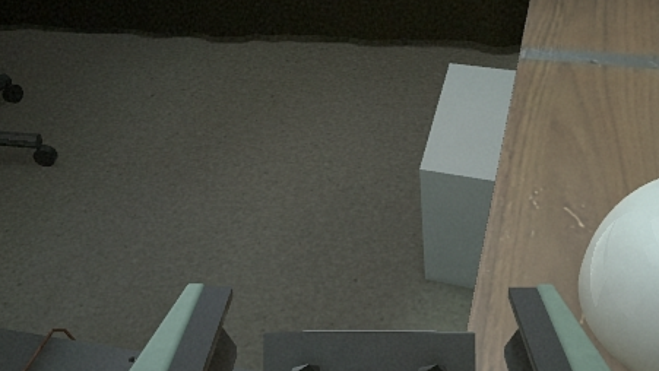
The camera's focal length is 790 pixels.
> Quick one: depth of pixel [656, 269]? Give it in m.
approx. 0.38 m
> How far from the camera would you say pixel [544, 15] is? Give it in m.
approx. 0.69 m
> What's the z-distance of pixel [418, 288] from the camera? Give it in m.
approx. 1.61 m
> Check: pixel [317, 138] nearer than 1 m to camera? Yes or no?
no
> Given pixel [113, 266] and pixel [122, 168], return the one closer to the camera.
pixel [113, 266]
